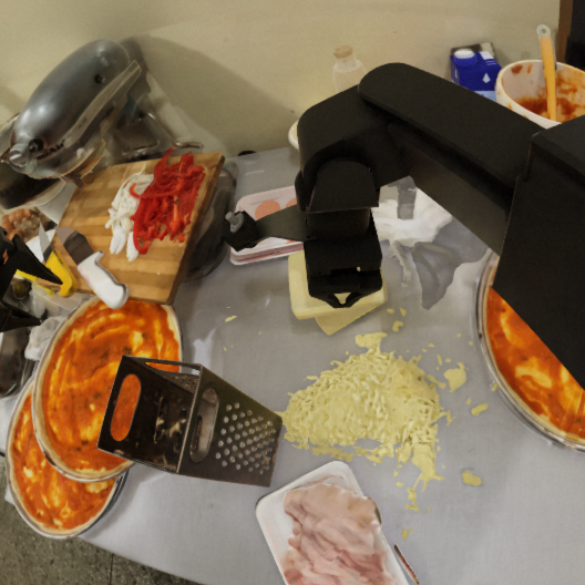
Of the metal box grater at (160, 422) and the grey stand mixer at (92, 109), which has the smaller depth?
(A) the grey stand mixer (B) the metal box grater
B
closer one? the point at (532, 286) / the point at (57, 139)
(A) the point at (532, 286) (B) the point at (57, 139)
A
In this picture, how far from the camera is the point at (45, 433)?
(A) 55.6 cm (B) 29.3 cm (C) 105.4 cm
A
